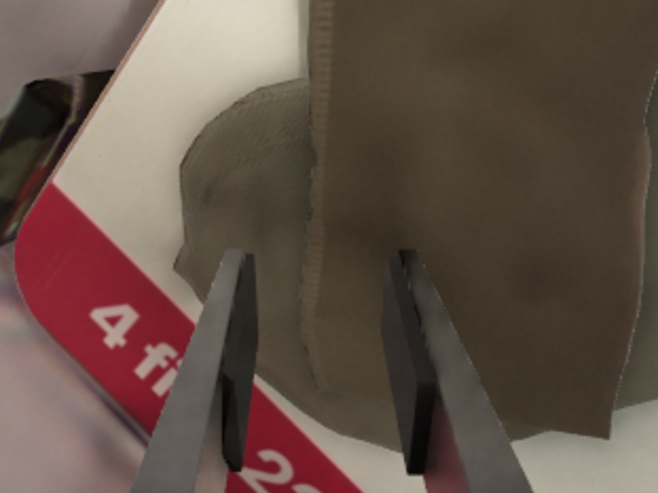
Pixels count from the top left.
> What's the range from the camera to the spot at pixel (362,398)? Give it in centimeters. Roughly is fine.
approx. 20 cm
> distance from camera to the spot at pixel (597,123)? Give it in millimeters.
approx. 138 mm
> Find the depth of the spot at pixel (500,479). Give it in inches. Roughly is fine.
approx. 3 in
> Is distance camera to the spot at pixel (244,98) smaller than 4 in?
no
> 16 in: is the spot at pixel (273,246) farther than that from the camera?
no
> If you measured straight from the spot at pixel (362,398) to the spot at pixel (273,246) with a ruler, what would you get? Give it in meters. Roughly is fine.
approx. 0.06 m
